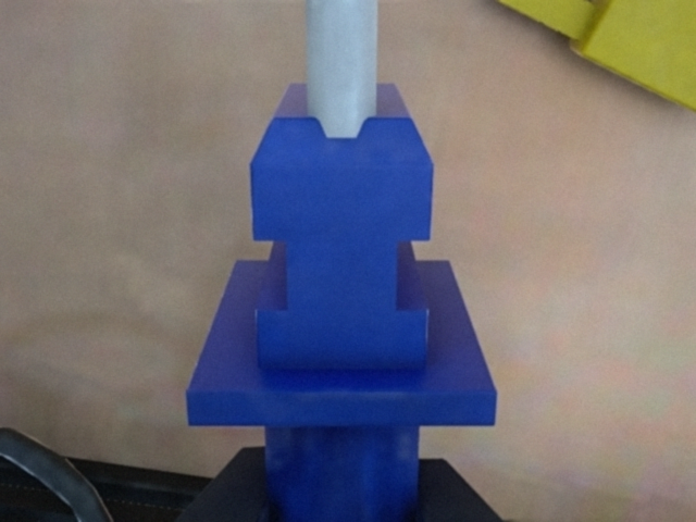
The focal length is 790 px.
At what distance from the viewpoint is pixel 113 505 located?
183 millimetres

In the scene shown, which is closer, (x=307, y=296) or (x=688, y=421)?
(x=307, y=296)

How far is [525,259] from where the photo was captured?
17.2 cm

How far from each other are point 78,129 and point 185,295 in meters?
0.042

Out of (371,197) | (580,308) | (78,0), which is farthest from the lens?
(580,308)

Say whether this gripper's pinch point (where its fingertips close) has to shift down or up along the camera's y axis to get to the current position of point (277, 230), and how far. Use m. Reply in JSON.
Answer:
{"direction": "up", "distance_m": 0.033}

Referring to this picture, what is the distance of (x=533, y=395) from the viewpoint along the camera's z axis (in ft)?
0.612

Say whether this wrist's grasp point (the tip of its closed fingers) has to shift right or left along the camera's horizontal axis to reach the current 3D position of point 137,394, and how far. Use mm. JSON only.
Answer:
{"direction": "left", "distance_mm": 49}

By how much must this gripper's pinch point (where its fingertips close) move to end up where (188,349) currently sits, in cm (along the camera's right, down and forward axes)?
(-3.6, -1.0, 7.8)

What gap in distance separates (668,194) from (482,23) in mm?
54

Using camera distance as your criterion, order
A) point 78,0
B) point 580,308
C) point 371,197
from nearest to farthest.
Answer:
point 371,197 < point 78,0 < point 580,308

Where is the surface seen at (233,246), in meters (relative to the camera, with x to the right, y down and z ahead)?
(-0.025, -0.003, 0.173)

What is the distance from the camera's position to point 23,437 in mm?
162

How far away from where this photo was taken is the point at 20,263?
17.6 cm

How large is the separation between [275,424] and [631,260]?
0.389ft

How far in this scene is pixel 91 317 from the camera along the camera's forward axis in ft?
0.593

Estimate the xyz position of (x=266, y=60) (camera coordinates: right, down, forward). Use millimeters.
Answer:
(-16, -40, 156)

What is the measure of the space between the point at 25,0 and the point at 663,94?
0.122 meters

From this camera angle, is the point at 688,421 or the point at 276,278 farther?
the point at 688,421

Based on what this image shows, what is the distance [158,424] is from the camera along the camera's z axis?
0.631ft

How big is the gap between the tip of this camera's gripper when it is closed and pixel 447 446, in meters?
0.092

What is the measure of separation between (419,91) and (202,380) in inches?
3.81

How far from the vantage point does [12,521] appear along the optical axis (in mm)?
176

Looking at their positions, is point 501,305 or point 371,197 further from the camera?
point 501,305

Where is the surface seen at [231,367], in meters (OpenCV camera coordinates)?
(-0.012, 0.011, 0.080)

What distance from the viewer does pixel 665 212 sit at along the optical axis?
0.167 metres

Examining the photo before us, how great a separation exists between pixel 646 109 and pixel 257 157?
0.366 feet
